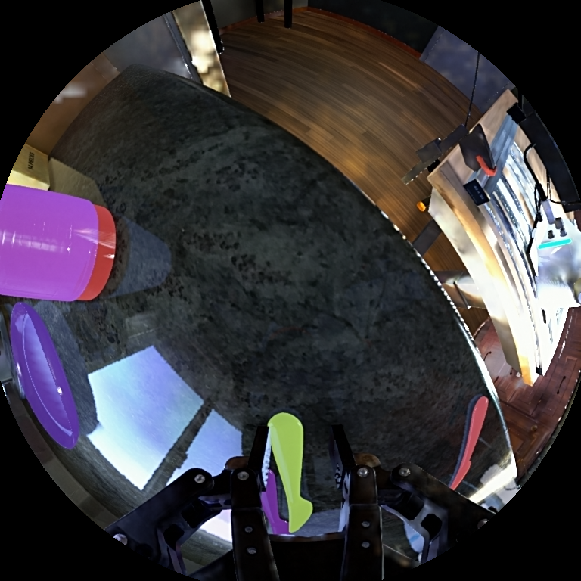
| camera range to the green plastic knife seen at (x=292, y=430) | 10.5 cm |
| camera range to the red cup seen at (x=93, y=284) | 9.8 cm |
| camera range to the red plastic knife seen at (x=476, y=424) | 10.9 cm |
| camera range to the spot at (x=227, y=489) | 5.7 cm |
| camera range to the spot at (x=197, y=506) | 5.3 cm |
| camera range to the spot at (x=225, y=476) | 6.6 cm |
